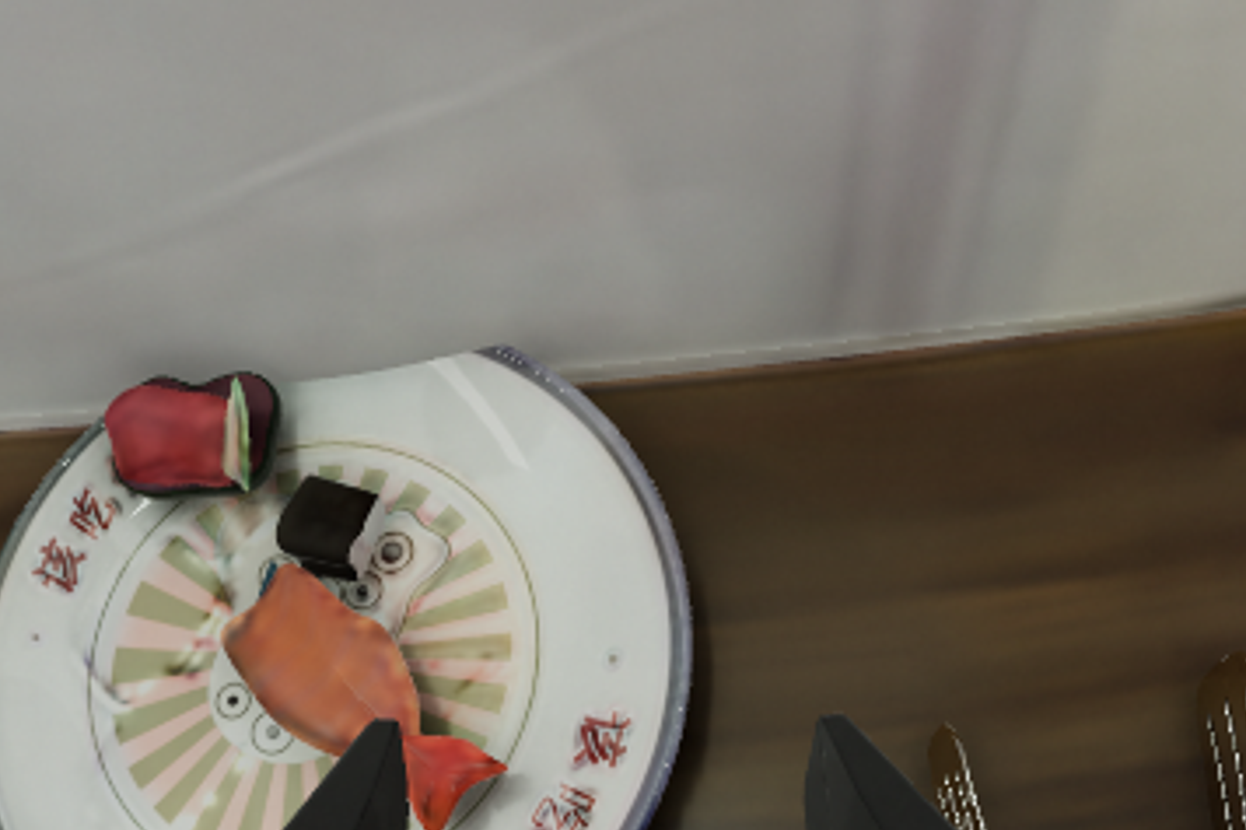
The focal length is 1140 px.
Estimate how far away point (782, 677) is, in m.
0.258
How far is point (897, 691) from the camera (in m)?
0.250
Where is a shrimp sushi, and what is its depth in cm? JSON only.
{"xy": [320, 688], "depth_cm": 23.6}
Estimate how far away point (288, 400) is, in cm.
31.0
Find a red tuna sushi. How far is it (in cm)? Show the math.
Pixel: (159, 429)
Endpoints: (192, 385), (197, 496)
Size in the image = √((197 - 192)² + (496 - 385)²) = 111 px
True size ≈ 3.0 cm
Depth = focal length × true size / size in the image = 1140 × 3.0 / 111 = 30.8 cm
